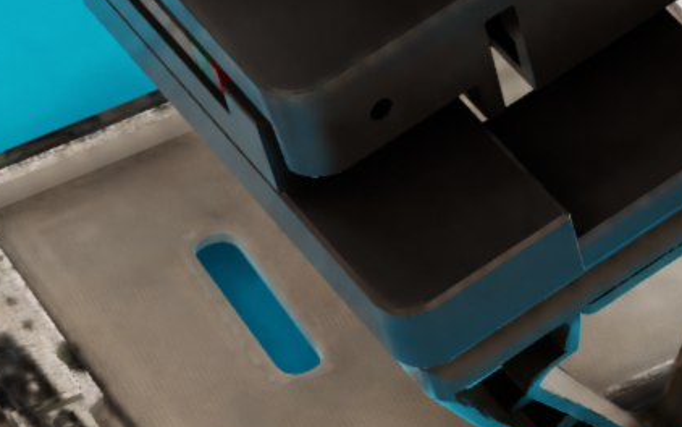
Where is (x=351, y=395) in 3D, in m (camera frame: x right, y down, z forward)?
(0.001, 0.021, 0.489)

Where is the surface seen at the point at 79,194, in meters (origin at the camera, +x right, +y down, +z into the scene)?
(-0.032, -0.002, 0.510)

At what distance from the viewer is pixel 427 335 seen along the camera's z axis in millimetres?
402

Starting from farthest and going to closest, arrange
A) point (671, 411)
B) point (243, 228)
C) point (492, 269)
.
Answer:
point (243, 228) → point (671, 411) → point (492, 269)

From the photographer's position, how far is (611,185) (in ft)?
1.34

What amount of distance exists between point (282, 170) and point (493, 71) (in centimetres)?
2.3

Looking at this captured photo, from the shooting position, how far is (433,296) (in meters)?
0.40

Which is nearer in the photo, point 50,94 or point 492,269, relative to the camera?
point 492,269

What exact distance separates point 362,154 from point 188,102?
0.089ft

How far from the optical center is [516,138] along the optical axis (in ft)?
1.36

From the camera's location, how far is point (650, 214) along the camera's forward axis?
0.41 m

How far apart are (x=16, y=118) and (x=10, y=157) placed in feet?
0.07

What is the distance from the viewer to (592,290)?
16.22 inches

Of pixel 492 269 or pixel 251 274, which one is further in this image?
pixel 251 274

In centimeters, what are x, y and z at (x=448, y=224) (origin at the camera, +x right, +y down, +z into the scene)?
(1.0, 0.1, 40.5)

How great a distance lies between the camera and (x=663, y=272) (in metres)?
0.50

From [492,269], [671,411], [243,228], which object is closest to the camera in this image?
[492,269]

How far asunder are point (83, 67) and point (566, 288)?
0.14m

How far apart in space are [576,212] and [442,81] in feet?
0.06

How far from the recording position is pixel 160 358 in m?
0.49

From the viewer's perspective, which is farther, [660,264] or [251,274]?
[251,274]

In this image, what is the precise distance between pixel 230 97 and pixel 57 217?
10.5 centimetres

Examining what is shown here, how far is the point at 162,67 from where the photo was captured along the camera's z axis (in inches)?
16.78
